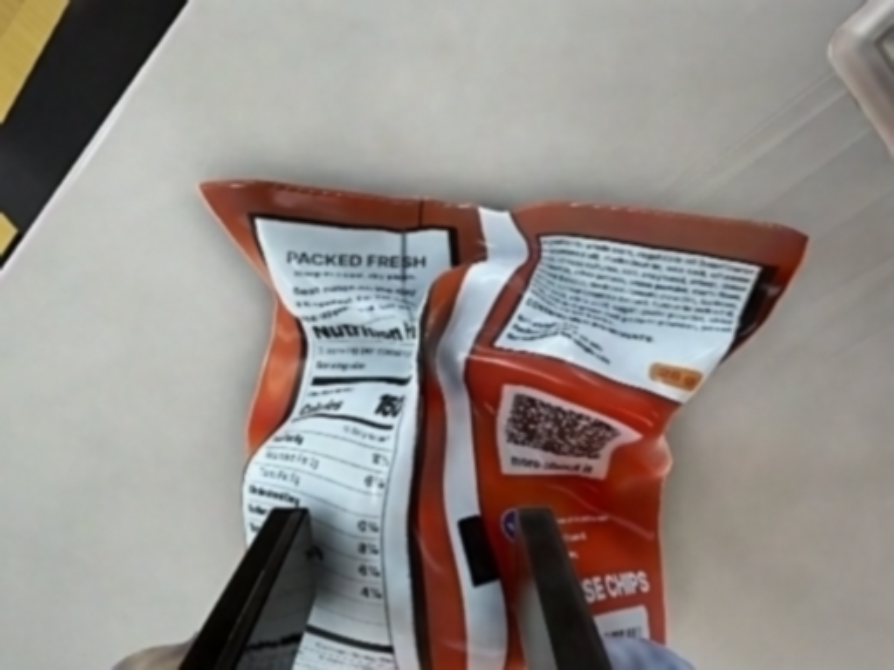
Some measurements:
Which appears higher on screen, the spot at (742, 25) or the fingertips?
the spot at (742, 25)
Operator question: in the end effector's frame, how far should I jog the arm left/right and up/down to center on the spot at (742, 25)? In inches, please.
3.0 inches to the right, 4.2 inches up
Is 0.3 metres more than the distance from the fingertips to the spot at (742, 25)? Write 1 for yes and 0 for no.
1
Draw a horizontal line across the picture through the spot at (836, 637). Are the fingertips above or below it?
above
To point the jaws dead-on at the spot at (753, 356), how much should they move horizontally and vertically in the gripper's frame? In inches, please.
3.8 inches to the right, 0.9 inches up
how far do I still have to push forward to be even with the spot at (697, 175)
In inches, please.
1.8 inches
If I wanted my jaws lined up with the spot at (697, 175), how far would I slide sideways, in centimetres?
7.1 centimetres to the right
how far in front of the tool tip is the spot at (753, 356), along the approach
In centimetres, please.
4.5 centimetres
